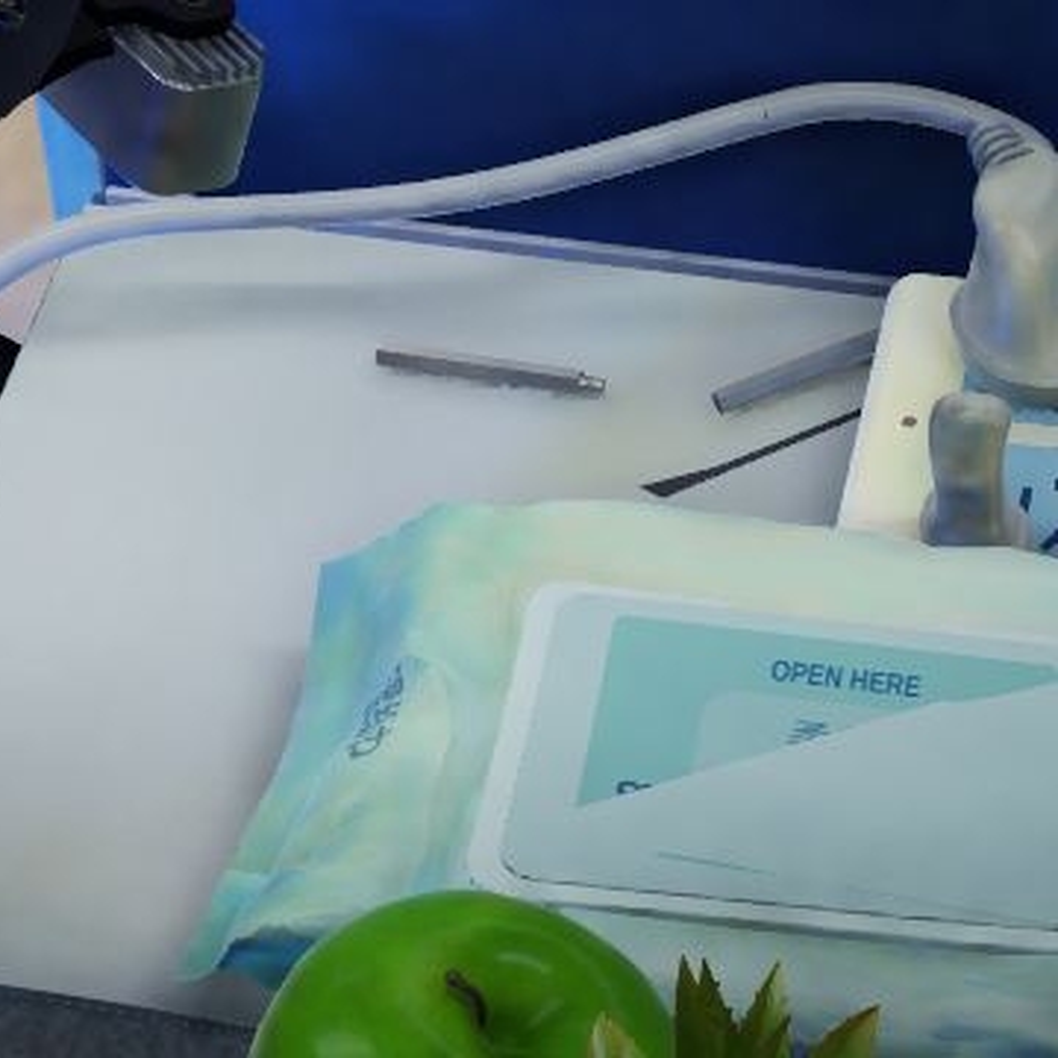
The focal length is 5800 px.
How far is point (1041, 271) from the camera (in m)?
1.170
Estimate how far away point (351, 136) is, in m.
1.274
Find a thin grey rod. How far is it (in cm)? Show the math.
Pixel: (486, 365)
Endpoints: (376, 353), (604, 385)
Span in pixels = √((604 − 376)² + (385 − 353)²) = 230 px
Real span ≈ 5.1 cm
Depth = focal length × real span ÷ span in pixels = 5800 × 5.1 ÷ 230 = 128.6 cm
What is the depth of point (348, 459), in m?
1.241
